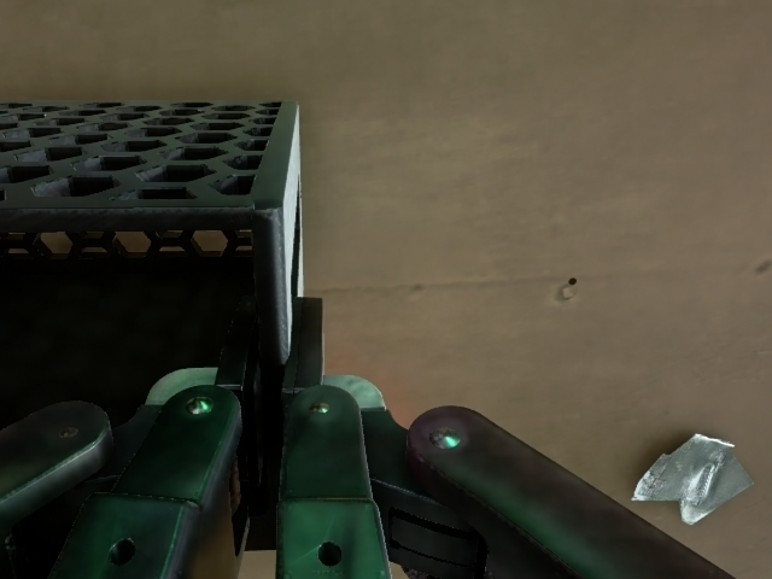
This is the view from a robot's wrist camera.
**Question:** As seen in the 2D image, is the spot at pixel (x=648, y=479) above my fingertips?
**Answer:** No.

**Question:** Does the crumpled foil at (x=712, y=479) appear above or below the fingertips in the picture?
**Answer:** In the picture, the crumpled foil at (x=712, y=479) is below the fingertips.

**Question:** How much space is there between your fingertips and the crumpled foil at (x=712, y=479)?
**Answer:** Looks like 30.2 cm.

